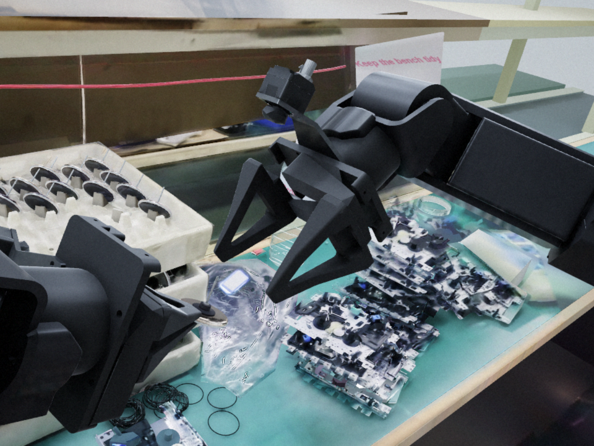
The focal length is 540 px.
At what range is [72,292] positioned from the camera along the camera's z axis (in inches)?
10.28

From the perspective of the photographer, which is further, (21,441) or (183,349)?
(183,349)

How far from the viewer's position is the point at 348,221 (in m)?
0.360

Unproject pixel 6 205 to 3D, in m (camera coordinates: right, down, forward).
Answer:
(-0.307, -0.019, 0.560)

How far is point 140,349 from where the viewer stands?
293 millimetres

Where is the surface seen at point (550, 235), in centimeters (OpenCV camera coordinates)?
(20.1, 1.0, 44.0)

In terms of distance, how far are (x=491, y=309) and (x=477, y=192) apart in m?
0.453

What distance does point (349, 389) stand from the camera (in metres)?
0.641

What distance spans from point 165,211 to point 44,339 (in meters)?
0.369

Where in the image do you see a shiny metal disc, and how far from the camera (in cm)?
(221,319), 38.4 cm

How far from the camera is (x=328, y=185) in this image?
0.374m

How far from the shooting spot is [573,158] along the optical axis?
433 mm

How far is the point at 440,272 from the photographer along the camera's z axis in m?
0.779

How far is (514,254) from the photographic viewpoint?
3.077 feet

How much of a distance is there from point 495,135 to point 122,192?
0.405 meters

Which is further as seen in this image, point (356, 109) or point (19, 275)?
point (356, 109)

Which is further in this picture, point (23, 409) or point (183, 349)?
point (183, 349)

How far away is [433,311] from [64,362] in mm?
624
